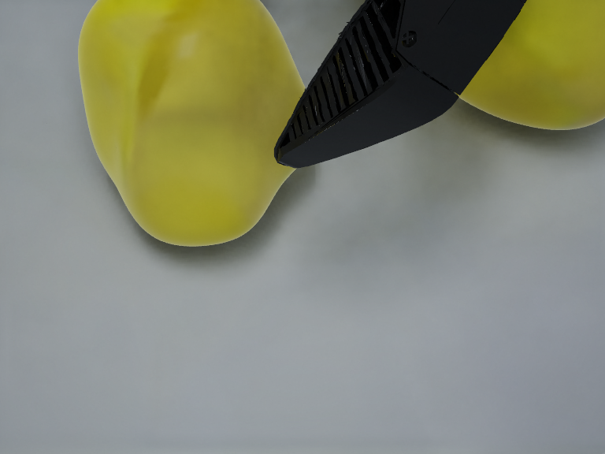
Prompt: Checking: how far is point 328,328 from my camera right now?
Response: About 304mm.

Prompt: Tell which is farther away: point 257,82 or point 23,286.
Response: Point 23,286, by depth.

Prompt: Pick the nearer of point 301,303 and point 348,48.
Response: Point 348,48 is closer to the camera.

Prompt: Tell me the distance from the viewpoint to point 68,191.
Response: The depth is 318mm.

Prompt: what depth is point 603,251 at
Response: Close to 326mm.

